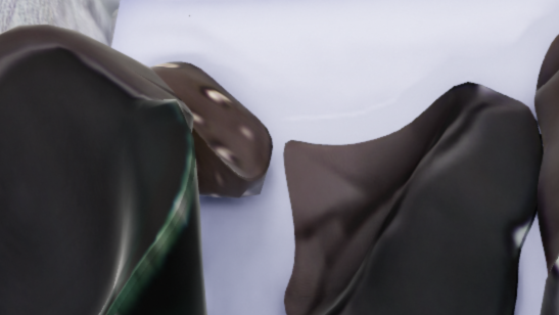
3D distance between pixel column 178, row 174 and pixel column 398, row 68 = 184 mm
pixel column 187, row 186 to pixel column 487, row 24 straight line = 210 mm
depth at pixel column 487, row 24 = 354 mm
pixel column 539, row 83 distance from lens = 338 mm
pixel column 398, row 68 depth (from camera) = 353 mm
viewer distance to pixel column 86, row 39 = 230 mm
